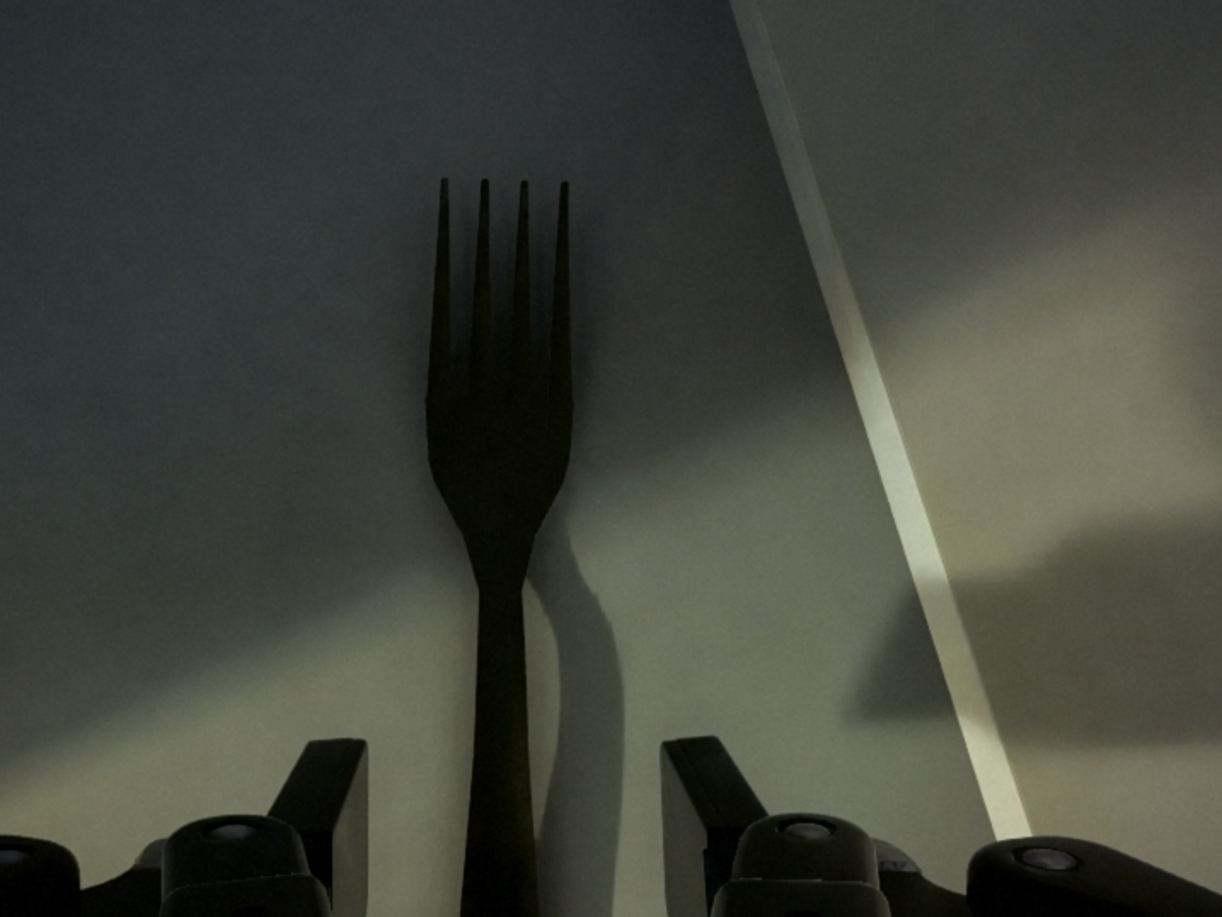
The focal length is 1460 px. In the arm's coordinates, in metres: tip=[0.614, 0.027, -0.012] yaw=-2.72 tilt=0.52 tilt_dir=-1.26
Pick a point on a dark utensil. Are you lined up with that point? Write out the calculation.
Dark utensil: at (518, 461)
Spot straight below the gripper: (491, 885)
Gap right in the picture ≈ 0.005 m
Gap up in the picture ≈ 0.073 m
Picture right, in the arm's axes = (cos(yaw), sin(yaw)) = (cos(-2.72), sin(-2.72)) = (-0.912, -0.409)
Picture up, in the arm's axes = (-sin(yaw), cos(yaw)) = (0.409, -0.912)
Move = gap right × picture right + gap up × picture up = 0.005 × (-0.912, -0.409) + 0.073 × (0.409, -0.912) = (0.025, -0.069) m
Goal = tip + move = (0.614, 0.027) + (0.025, -0.069) = (0.639, -0.042) m
Length of the move = √(0.025² + (-0.069)²) = 0.073 m
Lined up (within 0.02 m)? 0.073 ≥ 0.02, so no
